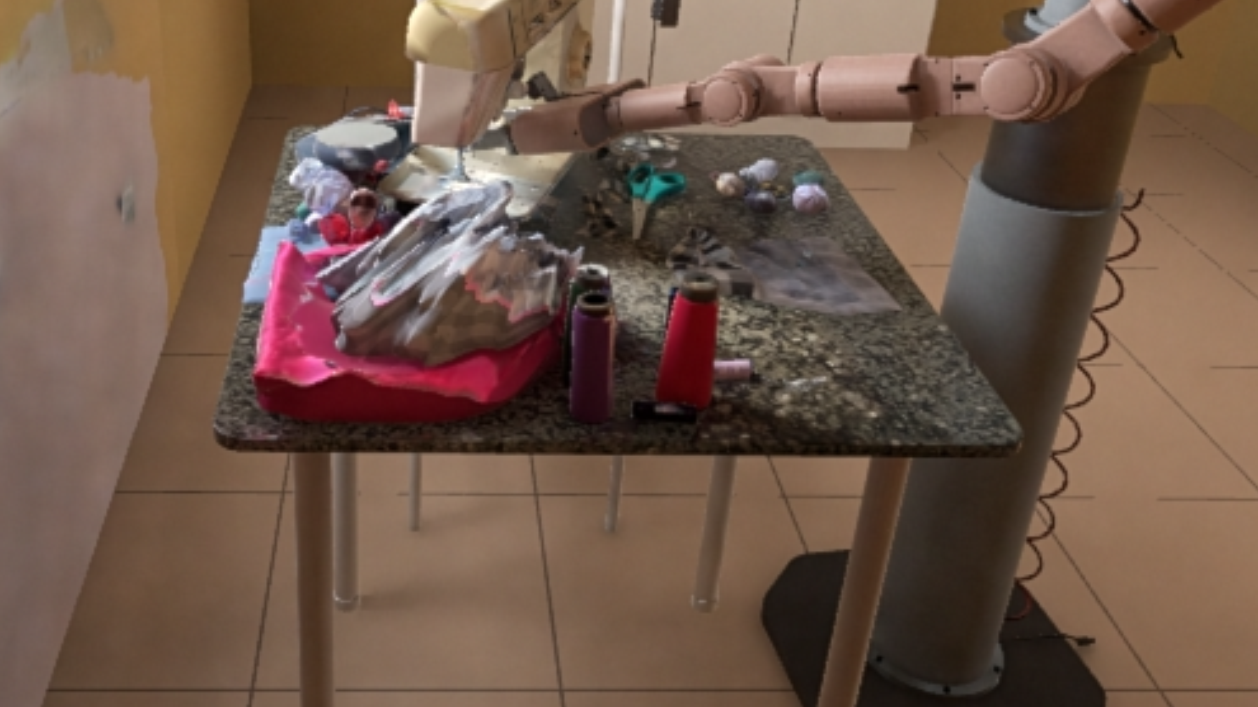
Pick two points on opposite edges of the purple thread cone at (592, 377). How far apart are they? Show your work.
True span ≈ 11.8 cm
Edge pixels: (592, 293), (592, 424)
Span in pixels = 424 − 293 = 131 px
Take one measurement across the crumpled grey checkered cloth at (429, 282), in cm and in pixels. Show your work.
True span ≈ 22.2 cm
Edge pixels: (333, 310), (556, 247)
Span in pixels = √((556 − 333)² + (310 − 247)²) = 232 px
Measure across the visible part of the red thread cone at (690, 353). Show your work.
True span ≈ 12.1 cm
Edge pixels: (680, 404), (706, 275)
Span in pixels = √((706 − 680)² + (404 − 275)²) = 132 px
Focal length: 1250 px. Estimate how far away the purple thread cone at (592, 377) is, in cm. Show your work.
Depth = focal length × true span ÷ span in pixels = 1250 × 11.8 ÷ 131 = 112.6 cm
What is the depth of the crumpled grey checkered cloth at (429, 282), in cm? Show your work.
Depth = focal length × true span ÷ span in pixels = 1250 × 22.2 ÷ 232 = 119.6 cm
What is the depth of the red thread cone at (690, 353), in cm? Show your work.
Depth = focal length × true span ÷ span in pixels = 1250 × 12.1 ÷ 132 = 114.6 cm
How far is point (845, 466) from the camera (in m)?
2.347
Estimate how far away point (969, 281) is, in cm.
159.0
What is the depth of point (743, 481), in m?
2.295
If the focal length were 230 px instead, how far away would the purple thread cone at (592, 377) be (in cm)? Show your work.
Depth = focal length × true span ÷ span in pixels = 230 × 11.8 ÷ 131 = 20.7 cm
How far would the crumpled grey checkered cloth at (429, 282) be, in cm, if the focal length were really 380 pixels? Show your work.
Depth = focal length × true span ÷ span in pixels = 380 × 22.2 ÷ 232 = 36.4 cm
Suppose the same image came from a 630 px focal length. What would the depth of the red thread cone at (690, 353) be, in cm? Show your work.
Depth = focal length × true span ÷ span in pixels = 630 × 12.1 ÷ 132 = 57.8 cm
